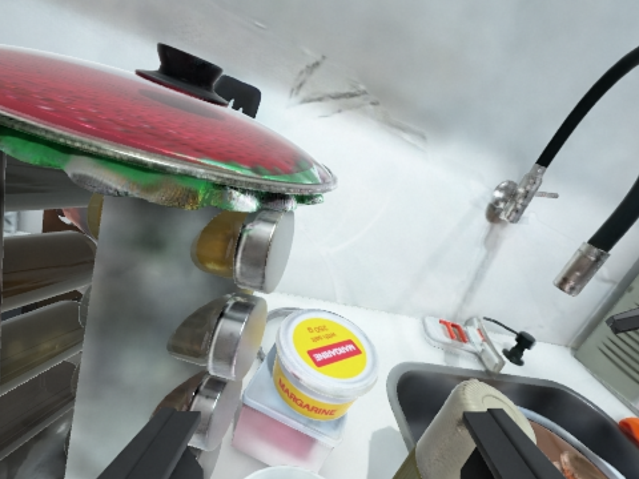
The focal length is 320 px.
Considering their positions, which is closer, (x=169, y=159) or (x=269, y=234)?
(x=169, y=159)

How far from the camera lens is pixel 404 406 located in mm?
585

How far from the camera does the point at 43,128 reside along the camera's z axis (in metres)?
0.105

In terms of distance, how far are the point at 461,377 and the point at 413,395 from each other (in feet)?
0.307

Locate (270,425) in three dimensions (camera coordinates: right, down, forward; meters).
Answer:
(-0.045, 0.175, 0.315)

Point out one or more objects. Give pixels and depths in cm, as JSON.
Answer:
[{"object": "large glass lid", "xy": [73, 111], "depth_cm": 11.7}, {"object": "spice jar", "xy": [234, 337], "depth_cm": 16.8}]

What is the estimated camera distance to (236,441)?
0.337 m

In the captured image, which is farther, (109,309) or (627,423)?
(627,423)

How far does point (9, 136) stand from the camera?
0.107 metres

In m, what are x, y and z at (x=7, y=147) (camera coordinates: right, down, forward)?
(-0.101, -0.031, 0.106)

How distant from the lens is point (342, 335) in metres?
0.354

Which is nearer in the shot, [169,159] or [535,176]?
[169,159]

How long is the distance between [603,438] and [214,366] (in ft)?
2.661

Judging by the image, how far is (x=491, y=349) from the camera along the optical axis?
0.620 m

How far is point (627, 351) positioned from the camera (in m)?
0.700

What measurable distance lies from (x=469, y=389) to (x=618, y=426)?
0.618 meters

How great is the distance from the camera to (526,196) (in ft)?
1.754

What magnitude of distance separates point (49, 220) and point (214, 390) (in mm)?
183
